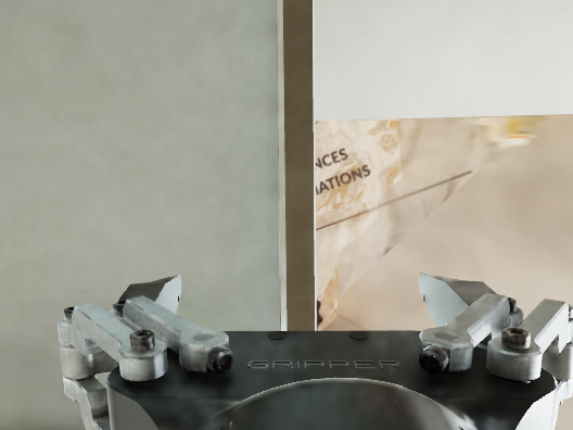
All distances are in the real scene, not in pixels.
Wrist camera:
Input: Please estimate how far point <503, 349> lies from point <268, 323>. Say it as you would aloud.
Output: Twenty-eight centimetres.
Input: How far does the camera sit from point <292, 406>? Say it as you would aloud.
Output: Eight centimetres.
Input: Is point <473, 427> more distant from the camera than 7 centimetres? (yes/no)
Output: Yes.
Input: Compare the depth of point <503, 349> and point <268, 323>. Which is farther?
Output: Point <268, 323>.
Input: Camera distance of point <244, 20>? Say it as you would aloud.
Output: Thirty-eight centimetres.
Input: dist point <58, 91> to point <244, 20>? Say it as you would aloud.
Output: Fourteen centimetres.
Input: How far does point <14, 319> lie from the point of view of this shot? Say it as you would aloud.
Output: Thirty-nine centimetres.
